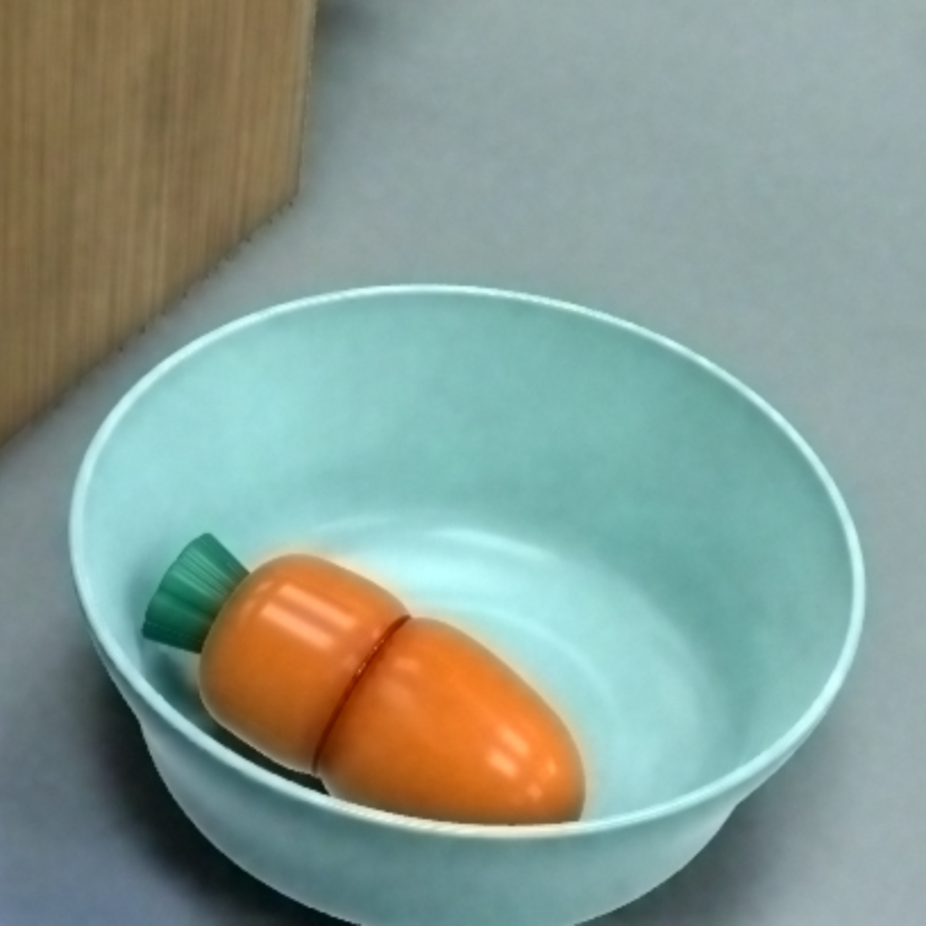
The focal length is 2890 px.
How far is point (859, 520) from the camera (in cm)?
56.1
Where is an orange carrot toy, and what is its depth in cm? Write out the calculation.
Position in the image: (309, 704)
Opposite edges: (161, 583), (580, 815)
Apparent span = √((580 − 161)² + (815 − 583)²) = 479 px
Real span ≈ 7.8 cm
Distance = focal length × real span ÷ apparent span = 2890 × 7.8 ÷ 479 = 47.1 cm
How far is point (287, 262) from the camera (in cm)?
59.4
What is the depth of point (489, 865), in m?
0.426
